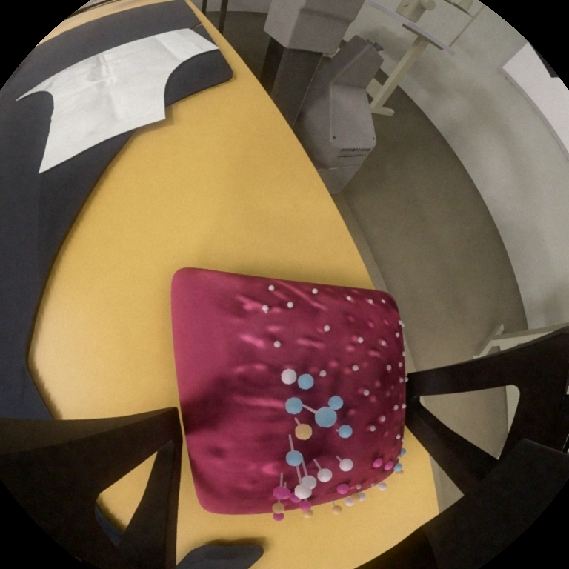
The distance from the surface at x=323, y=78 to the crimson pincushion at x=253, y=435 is 90.2cm.
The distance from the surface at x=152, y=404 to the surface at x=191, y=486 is 4.1cm.
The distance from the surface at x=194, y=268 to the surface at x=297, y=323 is 3.9cm.
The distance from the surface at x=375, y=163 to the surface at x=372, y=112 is 62.3cm.
